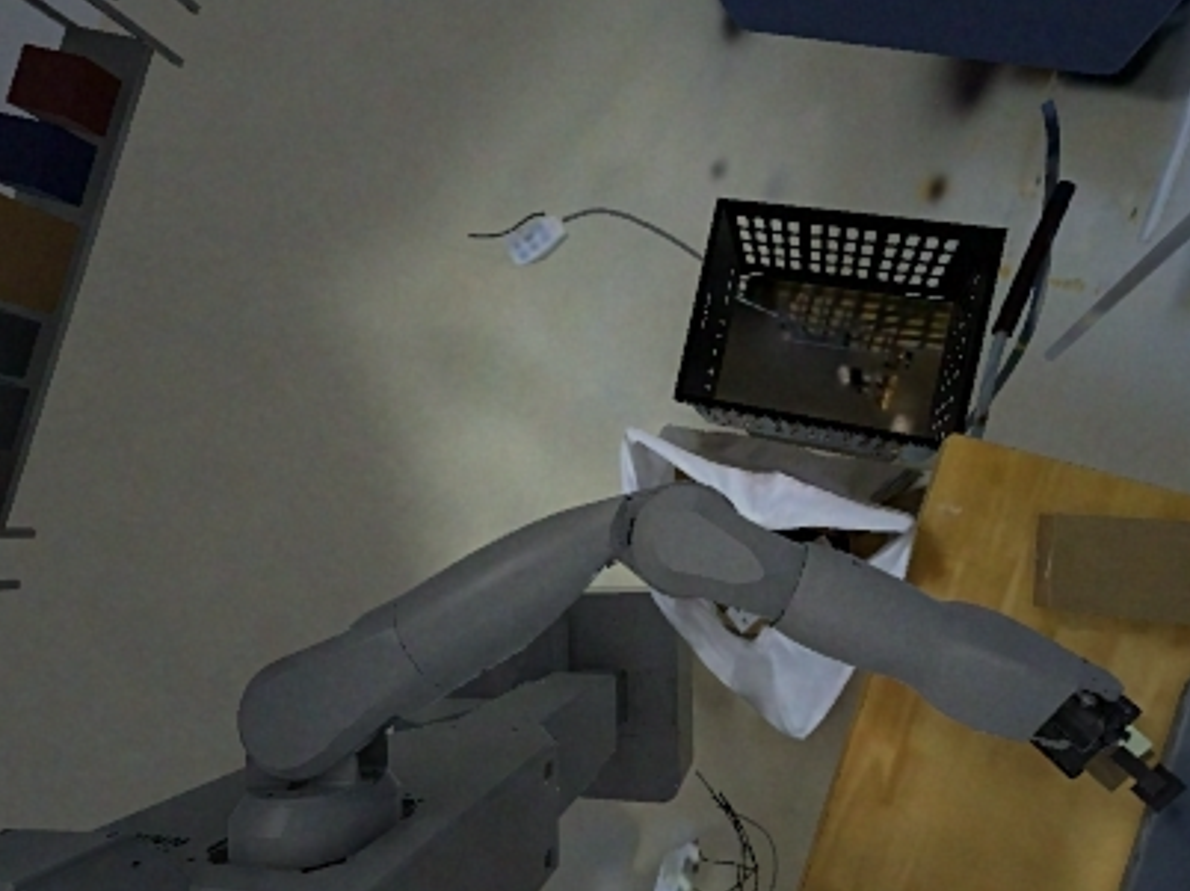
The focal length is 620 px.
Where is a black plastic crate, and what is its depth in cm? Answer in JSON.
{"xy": [874, 389], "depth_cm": 128.7}
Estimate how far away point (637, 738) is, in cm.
148.7
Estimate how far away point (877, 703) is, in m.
0.908
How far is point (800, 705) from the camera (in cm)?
108.3
